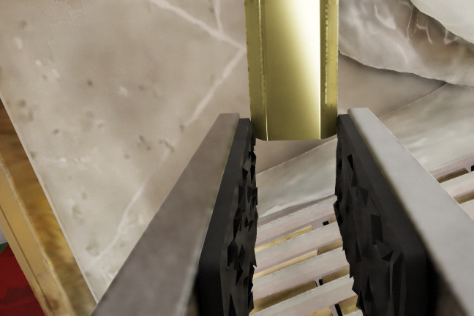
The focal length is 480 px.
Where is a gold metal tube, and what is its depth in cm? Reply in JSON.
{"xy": [307, 56], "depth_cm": 8.3}
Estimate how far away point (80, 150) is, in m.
0.275
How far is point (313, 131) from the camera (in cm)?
8.8
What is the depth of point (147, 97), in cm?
26.5
